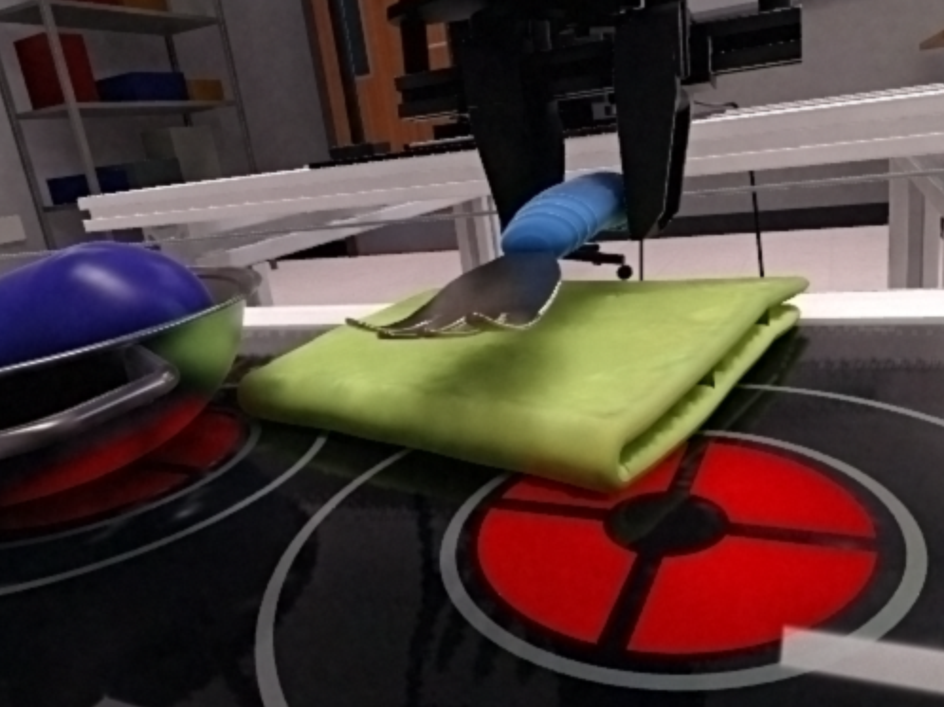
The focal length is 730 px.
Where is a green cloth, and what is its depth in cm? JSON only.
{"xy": [632, 381], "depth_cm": 12.1}
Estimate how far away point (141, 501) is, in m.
0.126
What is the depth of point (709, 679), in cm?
7.1
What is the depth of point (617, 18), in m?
0.181
